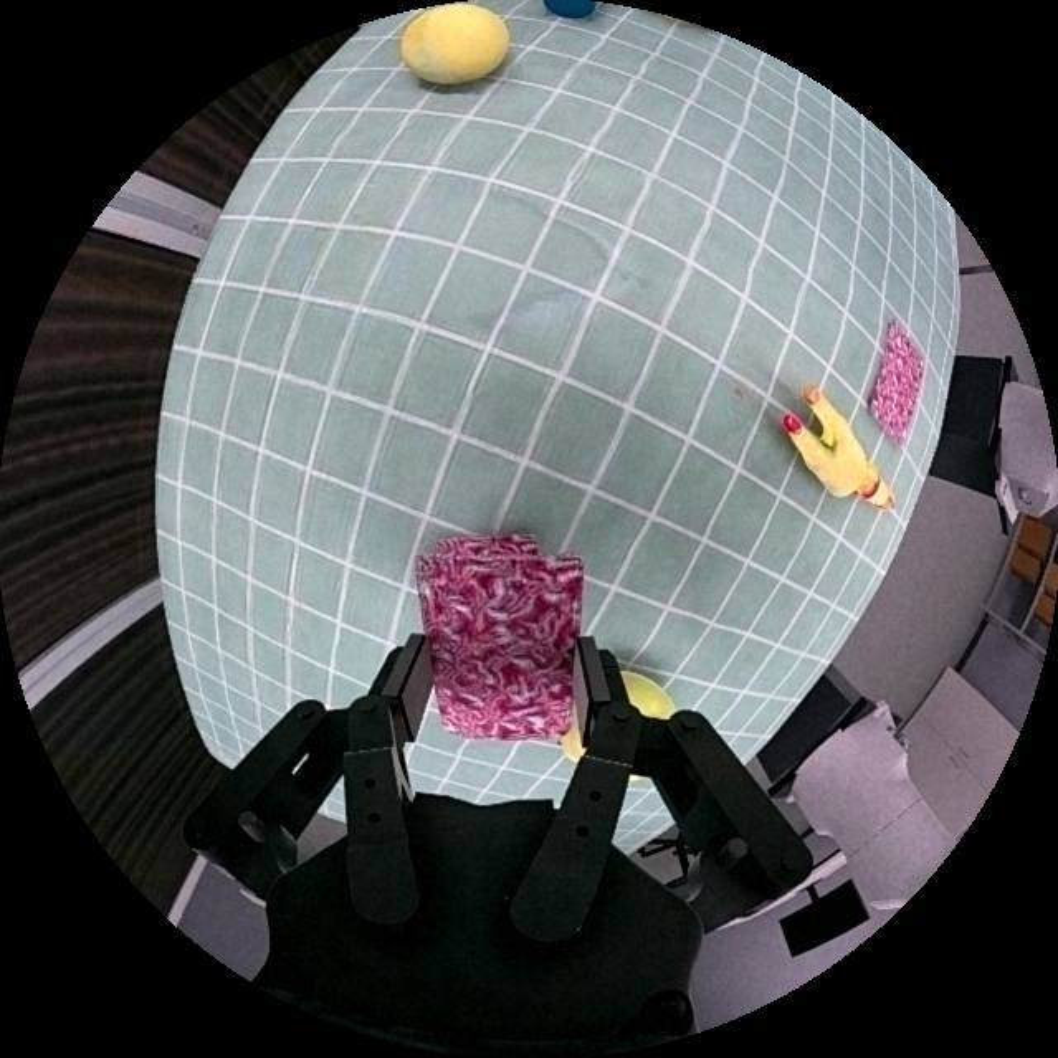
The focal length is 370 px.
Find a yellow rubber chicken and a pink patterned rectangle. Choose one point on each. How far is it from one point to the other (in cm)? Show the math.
Yellow rubber chicken: at (850, 471), depth ≈ 15.7 cm
Pink patterned rectangle: at (519, 667), depth ≈ 12.7 cm
Difference across the image ≈ 21.2 cm
Depth difference = 15.7 - 12.7 = 3.0 cm
Straight-line distance = √(difference across the image² + depth difference²) = √(21.2² + 3.0²) = 21.4 cm
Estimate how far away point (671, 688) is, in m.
0.235
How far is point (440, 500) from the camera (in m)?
0.190
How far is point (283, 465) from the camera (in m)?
0.179
